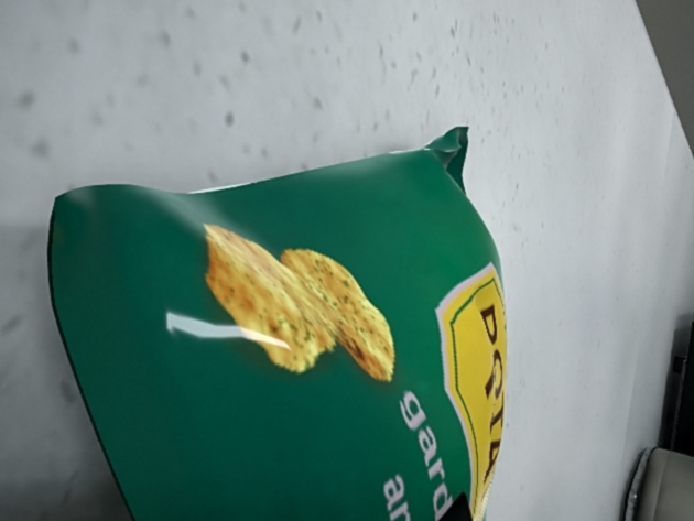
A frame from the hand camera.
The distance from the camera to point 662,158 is 0.627 metres.
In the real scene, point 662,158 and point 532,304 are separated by 0.371 metres, point to point.
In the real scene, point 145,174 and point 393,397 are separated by 0.053 metres, point to point.
